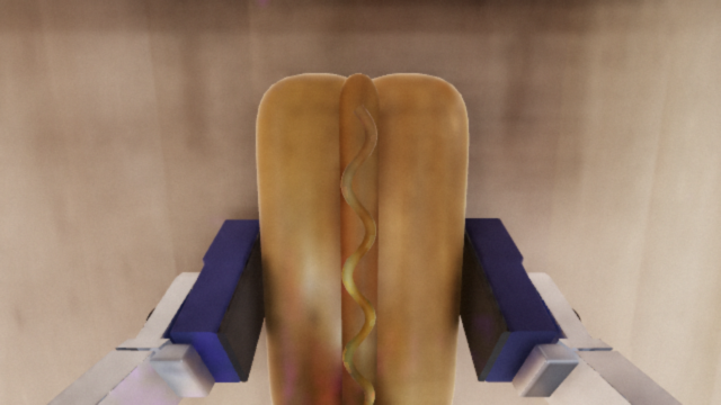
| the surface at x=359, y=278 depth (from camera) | 6.7cm |
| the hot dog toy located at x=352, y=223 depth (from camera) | 6.5cm |
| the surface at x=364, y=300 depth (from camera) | 6.7cm |
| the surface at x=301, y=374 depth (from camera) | 7.2cm |
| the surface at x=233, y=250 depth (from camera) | 7.2cm |
